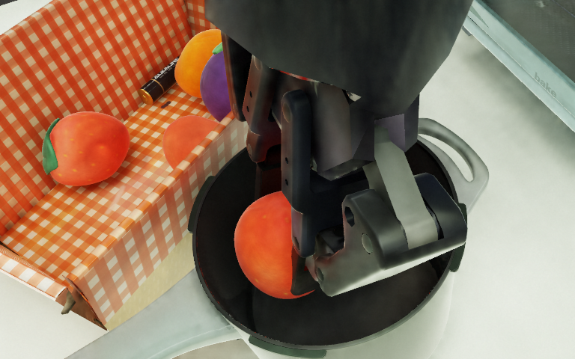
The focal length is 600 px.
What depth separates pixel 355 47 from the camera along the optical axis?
140 mm

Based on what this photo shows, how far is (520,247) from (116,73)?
0.288 meters

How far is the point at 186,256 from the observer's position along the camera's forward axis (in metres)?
0.308

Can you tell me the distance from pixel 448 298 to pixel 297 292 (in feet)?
0.214

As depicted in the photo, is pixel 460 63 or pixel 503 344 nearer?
pixel 503 344

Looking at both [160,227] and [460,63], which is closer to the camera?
[160,227]

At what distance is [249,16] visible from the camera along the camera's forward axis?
142 millimetres

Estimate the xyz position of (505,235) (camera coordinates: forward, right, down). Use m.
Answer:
(0.338, 0.123, 0.031)

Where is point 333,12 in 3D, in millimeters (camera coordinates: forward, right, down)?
(132, 10, -37)

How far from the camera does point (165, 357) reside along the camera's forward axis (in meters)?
0.242

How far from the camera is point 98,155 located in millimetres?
365

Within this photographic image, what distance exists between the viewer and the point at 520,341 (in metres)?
0.295

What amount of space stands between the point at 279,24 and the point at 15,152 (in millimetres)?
289

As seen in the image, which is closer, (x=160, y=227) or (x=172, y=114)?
(x=160, y=227)

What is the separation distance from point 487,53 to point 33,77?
0.320 metres

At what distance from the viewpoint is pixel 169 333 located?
0.800 feet

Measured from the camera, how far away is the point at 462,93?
42.4cm
